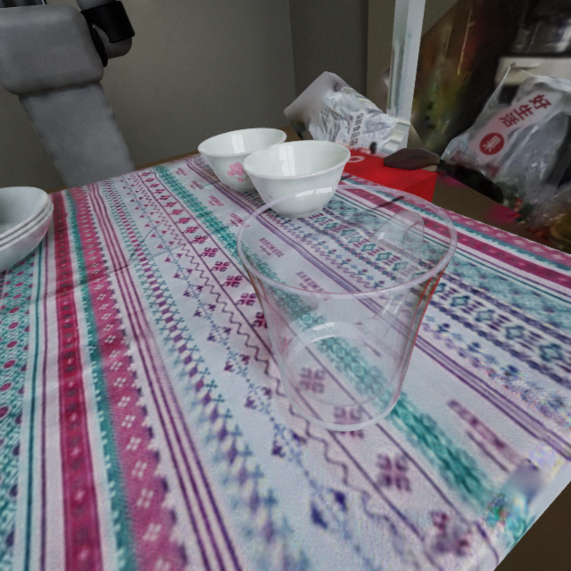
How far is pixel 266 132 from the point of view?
1.374 ft

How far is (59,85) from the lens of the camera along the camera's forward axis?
66.7cm

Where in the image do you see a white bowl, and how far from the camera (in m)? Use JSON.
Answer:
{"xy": [233, 148], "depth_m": 0.429}

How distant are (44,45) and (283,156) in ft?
2.052

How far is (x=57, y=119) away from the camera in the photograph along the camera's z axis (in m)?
0.708

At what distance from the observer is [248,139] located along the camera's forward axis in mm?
429

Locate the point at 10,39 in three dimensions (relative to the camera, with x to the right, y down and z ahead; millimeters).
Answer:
(-514, -459, 595)

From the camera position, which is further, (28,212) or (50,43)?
(50,43)

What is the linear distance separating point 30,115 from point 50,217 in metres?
0.556

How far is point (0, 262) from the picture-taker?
28.7cm

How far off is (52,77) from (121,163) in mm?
208

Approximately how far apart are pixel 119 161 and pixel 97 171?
0.058m

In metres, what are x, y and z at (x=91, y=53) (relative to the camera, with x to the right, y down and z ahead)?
(-0.405, -0.485, 0.665)

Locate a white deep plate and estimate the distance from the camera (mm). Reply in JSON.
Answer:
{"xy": [16, 251], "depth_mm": 294}

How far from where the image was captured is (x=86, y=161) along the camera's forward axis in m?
0.774

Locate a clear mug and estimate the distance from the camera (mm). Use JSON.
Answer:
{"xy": [347, 359], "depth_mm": 114}

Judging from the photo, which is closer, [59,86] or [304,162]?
[304,162]

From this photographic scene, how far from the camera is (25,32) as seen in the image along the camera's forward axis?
60.0 centimetres

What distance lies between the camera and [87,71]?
2.211ft

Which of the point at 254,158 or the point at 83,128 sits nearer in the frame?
the point at 254,158
